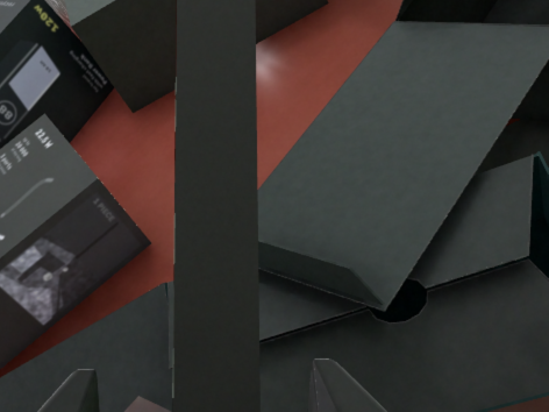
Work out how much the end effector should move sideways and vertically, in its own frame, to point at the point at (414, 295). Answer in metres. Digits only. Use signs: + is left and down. -0.11, 0.14
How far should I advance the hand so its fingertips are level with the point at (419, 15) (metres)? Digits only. 0.35
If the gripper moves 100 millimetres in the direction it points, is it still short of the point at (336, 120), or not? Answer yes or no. Yes.
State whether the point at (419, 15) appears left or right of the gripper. right
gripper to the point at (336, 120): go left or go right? right
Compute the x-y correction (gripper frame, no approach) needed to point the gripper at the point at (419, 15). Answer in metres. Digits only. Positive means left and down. -0.13, 0.04
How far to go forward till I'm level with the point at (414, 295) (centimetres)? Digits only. 23
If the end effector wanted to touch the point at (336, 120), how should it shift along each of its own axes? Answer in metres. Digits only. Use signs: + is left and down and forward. -0.07, 0.07, 0.27
